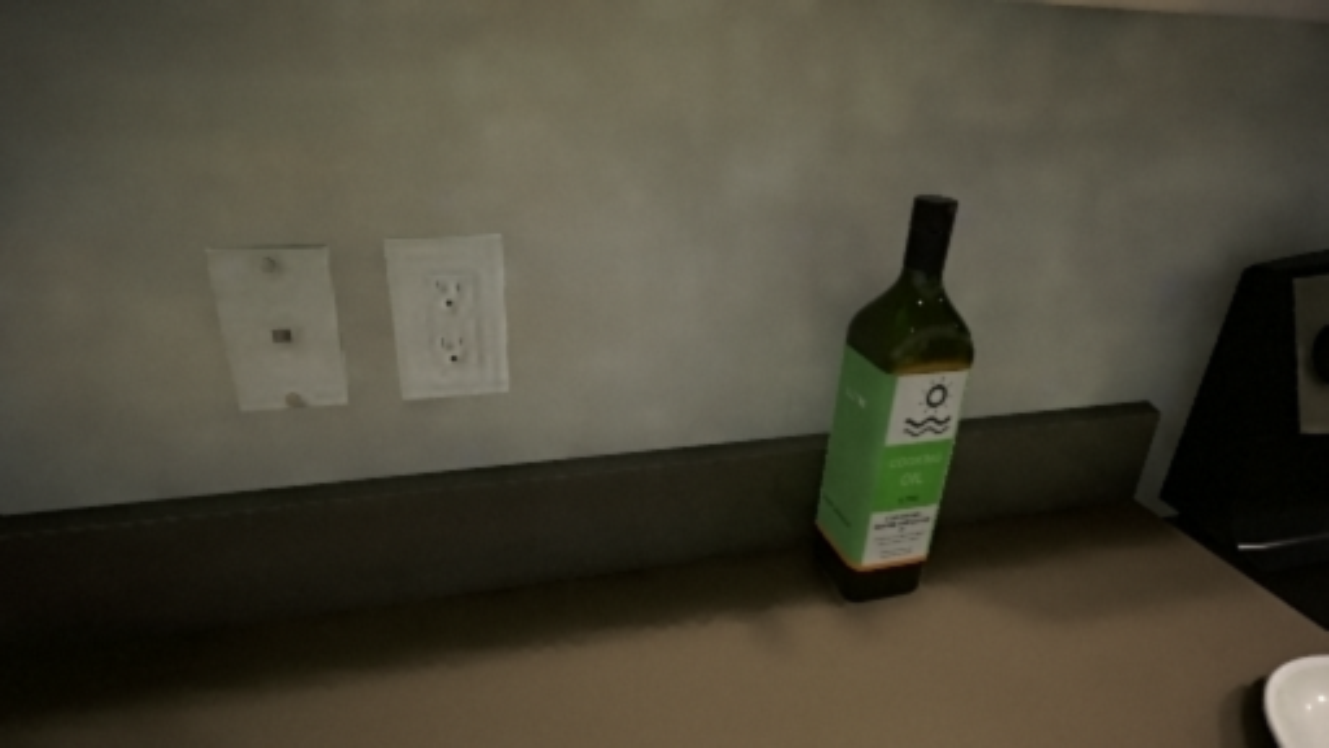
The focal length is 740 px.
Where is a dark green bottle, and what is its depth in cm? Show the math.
Location: (896, 510)
Edge pixels: (866, 602), (928, 231)
Size in pixels = sqrt((928 - 866)**2 + (602 - 231)**2) = 376 px
True size ~ 29.9 cm
Depth = focal length * true size / size in pixels = 740 * 29.9 / 376 = 58.8 cm
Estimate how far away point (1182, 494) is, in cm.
72.9
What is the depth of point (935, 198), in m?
0.51
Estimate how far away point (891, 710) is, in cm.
51.3
